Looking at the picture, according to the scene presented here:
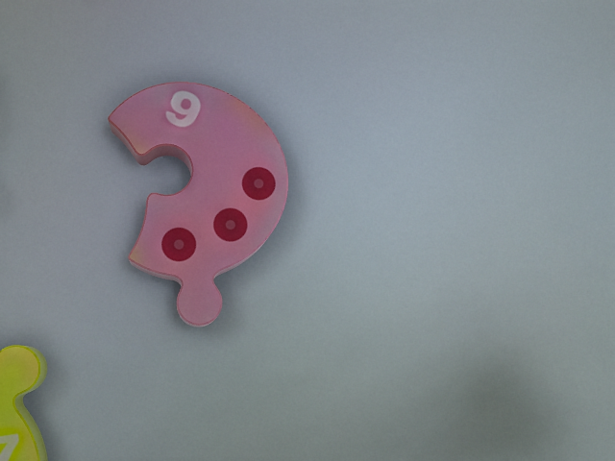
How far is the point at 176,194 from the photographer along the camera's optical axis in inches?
9.05

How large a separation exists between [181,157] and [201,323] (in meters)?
0.045

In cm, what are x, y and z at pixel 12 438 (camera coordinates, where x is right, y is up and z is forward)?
(-7.0, -4.9, 21.6)

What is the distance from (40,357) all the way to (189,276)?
42 millimetres

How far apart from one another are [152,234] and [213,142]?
2.8 centimetres

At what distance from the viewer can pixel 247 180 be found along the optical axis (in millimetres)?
233

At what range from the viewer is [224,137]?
0.234 meters

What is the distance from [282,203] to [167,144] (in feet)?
0.107

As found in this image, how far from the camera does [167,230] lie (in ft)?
0.749

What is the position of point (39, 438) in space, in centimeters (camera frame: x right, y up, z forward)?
(-6.6, -5.1, 22.5)

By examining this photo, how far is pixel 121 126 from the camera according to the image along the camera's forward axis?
9.07 inches

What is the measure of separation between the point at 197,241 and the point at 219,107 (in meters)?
0.035

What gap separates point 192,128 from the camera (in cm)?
23.3

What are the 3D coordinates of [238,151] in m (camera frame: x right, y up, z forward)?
(-0.018, 0.020, 0.234)

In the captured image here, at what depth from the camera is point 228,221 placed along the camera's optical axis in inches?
9.08

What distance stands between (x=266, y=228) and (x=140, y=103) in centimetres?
4.5

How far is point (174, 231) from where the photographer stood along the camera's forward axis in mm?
228

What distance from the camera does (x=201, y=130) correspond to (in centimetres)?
23.3
